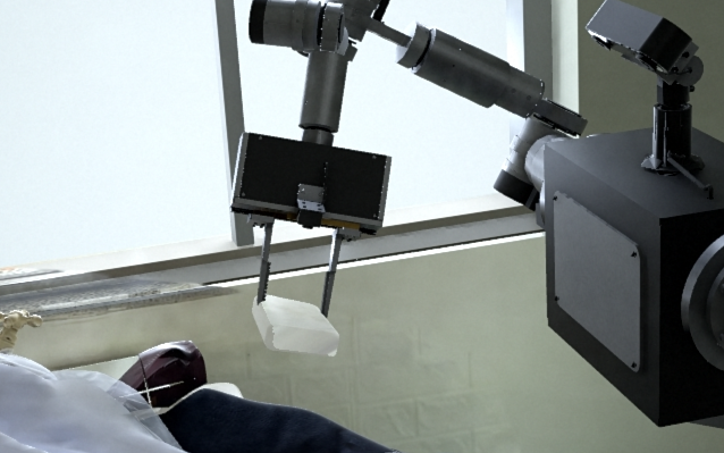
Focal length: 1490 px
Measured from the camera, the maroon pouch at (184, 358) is 174 cm away.
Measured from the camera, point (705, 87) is 255 cm away.
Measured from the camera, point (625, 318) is 158 cm away.
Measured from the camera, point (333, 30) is 159 cm away.
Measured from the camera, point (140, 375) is 172 cm away.
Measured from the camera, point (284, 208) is 156 cm away.
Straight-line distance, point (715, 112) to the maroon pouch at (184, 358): 122 cm.
